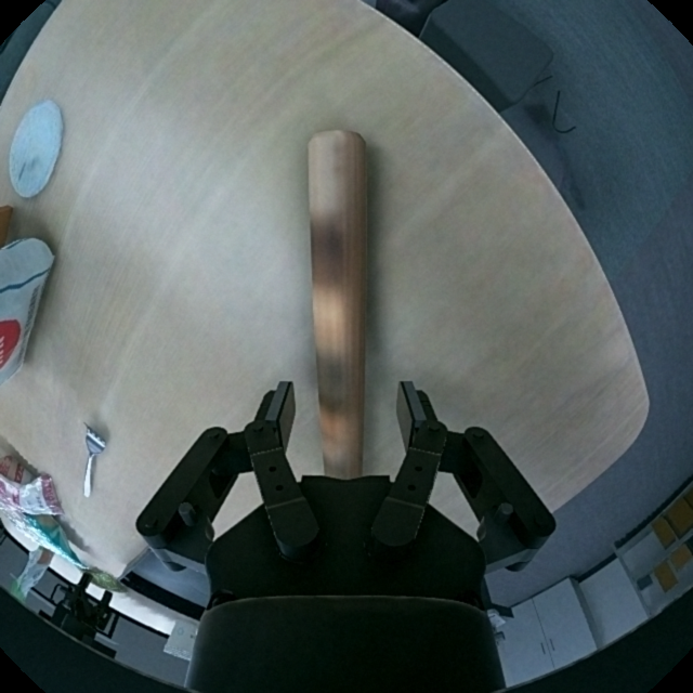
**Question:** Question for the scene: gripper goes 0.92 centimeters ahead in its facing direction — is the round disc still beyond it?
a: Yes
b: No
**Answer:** a

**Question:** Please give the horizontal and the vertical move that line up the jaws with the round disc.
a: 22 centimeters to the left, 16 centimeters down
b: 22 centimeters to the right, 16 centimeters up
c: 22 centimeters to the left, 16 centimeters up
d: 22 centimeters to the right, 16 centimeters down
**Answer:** c

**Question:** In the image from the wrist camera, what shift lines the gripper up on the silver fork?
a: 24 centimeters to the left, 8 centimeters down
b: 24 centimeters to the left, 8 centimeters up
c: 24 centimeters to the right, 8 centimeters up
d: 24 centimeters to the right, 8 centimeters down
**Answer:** a

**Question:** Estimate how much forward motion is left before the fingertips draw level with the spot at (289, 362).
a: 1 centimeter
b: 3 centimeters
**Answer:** b

